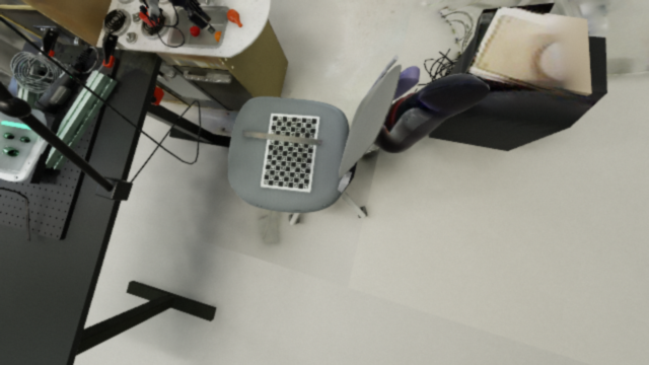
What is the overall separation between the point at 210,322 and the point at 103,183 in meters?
1.081

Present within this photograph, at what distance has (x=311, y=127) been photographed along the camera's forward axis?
33.97 inches

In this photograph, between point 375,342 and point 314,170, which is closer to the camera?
point 314,170

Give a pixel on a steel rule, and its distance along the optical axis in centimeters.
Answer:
(302,140), 85.9 centimeters

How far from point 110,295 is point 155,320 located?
0.376 m

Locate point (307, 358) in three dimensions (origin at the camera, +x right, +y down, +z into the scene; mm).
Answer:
(-90, 945, 1181)

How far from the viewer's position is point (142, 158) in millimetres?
1524

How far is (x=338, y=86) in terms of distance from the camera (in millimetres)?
1368

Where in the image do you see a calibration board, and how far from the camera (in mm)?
(292, 166), 853 mm

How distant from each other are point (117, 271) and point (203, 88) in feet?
4.309

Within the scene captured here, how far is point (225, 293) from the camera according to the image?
130.1 cm

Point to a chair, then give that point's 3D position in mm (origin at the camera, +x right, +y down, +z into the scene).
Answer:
(248,172), at (-305, -39, 888)

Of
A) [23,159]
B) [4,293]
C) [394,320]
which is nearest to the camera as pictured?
[23,159]

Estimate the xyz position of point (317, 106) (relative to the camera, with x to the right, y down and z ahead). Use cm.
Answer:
(-2.6, -30.3, 88.1)

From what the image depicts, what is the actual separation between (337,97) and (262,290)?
48.46 inches

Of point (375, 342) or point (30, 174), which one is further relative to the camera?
point (375, 342)

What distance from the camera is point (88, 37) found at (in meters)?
0.934

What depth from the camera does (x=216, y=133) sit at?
4.788ft

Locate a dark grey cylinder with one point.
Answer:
[51, 95]

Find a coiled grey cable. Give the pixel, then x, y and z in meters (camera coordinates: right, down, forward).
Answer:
[56,75], at (-0.876, -0.349, 0.718)

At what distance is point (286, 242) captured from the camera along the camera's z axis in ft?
4.217

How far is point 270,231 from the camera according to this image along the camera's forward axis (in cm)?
131.0
